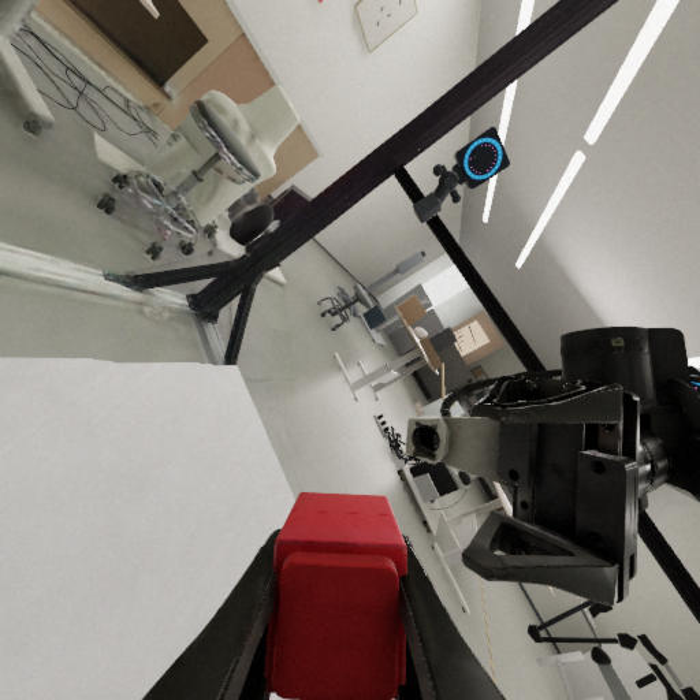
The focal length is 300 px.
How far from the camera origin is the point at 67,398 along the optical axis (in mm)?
226

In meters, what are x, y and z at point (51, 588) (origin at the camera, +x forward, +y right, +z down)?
(0.170, -0.167, 0.133)

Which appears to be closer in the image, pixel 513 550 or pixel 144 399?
pixel 513 550

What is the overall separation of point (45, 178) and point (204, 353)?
0.788 meters

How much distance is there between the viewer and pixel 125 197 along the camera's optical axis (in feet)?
4.539

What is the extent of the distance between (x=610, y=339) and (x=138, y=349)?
120.4cm

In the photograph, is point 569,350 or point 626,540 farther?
point 569,350

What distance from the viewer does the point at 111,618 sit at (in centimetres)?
18.5

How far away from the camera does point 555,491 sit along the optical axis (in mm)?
182

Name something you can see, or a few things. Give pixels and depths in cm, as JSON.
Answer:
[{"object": "red toy building block", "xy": [354, 626], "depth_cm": 6.5}]

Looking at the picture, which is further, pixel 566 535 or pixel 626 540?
pixel 566 535

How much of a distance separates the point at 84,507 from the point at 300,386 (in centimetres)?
173.0

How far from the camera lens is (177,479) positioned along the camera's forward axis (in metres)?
0.267

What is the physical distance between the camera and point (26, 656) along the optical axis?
0.496ft

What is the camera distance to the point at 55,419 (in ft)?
0.698

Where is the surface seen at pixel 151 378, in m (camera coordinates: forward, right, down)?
(0.298, -0.195, 0.027)

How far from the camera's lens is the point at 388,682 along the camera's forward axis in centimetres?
6.4
